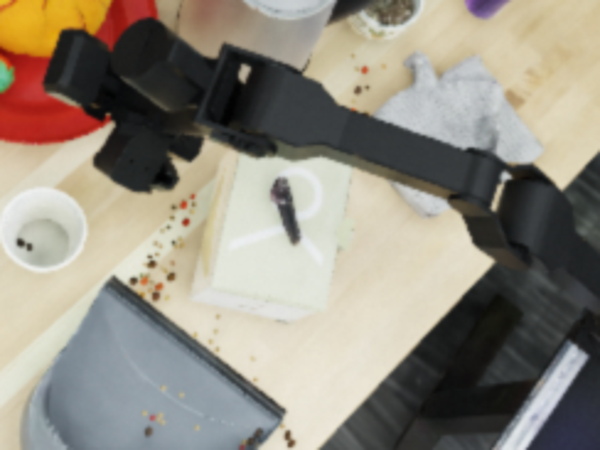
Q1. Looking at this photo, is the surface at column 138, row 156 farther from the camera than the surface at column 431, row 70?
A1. no

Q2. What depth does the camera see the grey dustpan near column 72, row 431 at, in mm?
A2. Close to 1238mm.

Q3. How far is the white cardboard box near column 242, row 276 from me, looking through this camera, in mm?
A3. I'd say 1150mm.

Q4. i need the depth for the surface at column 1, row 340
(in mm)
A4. Depth: 1242mm.

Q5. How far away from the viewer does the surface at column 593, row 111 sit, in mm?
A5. Depth: 1431mm.

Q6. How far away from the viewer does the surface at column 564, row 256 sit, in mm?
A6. Maybe 1092mm.

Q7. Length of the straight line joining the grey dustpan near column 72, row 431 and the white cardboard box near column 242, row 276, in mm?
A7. Approximately 251mm.

